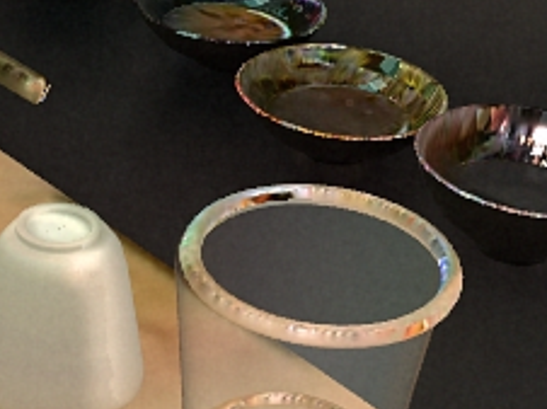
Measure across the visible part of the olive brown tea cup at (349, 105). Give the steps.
True span ≈ 8.2 cm
Endpoints: (245, 105), (447, 105)
Span in pixels = 447 − 245 = 202 px
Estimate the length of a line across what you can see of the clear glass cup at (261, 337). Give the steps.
True span ≈ 6.7 cm
Endpoints: (176, 304), (411, 397)
Span in pixels = √((411 − 176)² + (397 − 304)²) = 253 px
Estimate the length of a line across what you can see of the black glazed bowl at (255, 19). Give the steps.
True span ≈ 8.0 cm
Endpoints: (143, 19), (323, 19)
Span in pixels = 323 − 143 = 180 px
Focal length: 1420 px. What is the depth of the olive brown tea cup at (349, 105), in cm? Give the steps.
Distance from the camera = focal length × true span ÷ span in pixels = 1420 × 8.2 ÷ 202 = 57.6 cm
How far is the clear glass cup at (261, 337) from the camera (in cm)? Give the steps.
Distance from the camera = focal length × true span ÷ span in pixels = 1420 × 6.7 ÷ 253 = 37.6 cm
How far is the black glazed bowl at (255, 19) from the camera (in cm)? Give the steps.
Distance from the camera = focal length × true span ÷ span in pixels = 1420 × 8.0 ÷ 180 = 63.1 cm
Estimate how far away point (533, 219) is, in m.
0.479
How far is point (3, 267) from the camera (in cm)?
40.6
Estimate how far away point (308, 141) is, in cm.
53.9
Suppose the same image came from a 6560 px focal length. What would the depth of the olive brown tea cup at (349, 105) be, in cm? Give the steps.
Distance from the camera = focal length × true span ÷ span in pixels = 6560 × 8.2 ÷ 202 = 266.3 cm
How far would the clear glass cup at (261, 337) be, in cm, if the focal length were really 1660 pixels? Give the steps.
Distance from the camera = focal length × true span ÷ span in pixels = 1660 × 6.7 ÷ 253 = 44.0 cm
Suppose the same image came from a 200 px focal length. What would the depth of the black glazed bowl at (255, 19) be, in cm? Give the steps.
Distance from the camera = focal length × true span ÷ span in pixels = 200 × 8.0 ÷ 180 = 8.9 cm
